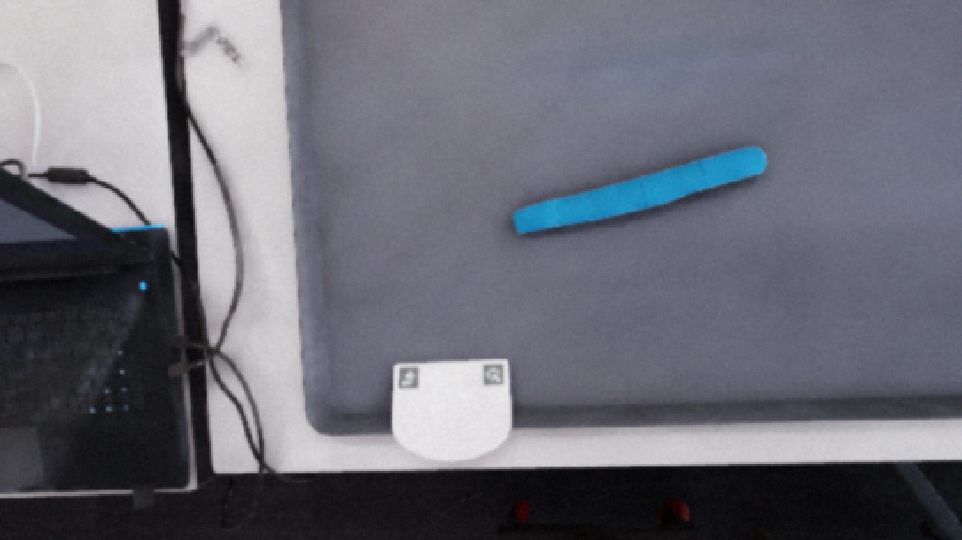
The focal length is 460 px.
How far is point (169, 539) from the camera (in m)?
1.262
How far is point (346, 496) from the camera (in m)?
1.210
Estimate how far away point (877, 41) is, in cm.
43.5
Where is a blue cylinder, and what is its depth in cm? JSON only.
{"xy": [718, 172], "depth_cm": 42.9}
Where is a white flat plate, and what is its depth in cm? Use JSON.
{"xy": [442, 427], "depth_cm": 45.5}
